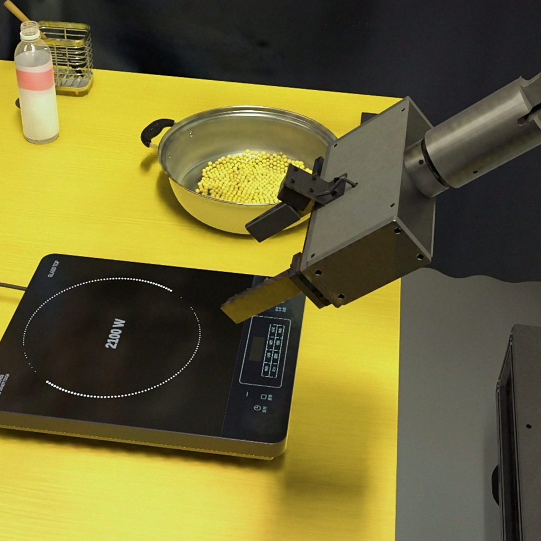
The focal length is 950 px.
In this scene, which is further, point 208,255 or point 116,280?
point 208,255

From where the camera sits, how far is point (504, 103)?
0.641m

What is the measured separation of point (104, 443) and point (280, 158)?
0.634 metres

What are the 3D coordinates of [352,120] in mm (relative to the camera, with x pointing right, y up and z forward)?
(145, 266, 1683)

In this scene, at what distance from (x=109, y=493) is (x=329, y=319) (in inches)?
15.38

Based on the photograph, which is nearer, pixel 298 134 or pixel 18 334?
pixel 18 334

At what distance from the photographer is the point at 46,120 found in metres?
1.548

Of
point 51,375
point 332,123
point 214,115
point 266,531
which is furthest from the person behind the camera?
point 332,123

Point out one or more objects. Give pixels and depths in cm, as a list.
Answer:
- black induction cooktop (74,328): 114.6 cm
- silver steel pot (252,127): 154.1 cm
- silver wire utensil holder (67,75): 175.5 cm
- bottle (40,57): 148.2 cm

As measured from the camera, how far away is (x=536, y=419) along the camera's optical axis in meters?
1.567

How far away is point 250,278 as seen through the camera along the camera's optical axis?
123.6 cm

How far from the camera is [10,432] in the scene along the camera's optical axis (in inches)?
42.73

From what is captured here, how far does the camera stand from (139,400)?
41.68 inches

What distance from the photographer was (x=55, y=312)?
1.168m

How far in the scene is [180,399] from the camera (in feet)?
3.484

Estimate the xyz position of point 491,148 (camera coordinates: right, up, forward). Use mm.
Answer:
(152, 83, 651)

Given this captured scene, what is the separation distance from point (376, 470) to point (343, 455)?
0.137ft

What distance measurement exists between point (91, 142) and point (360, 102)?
1.632ft
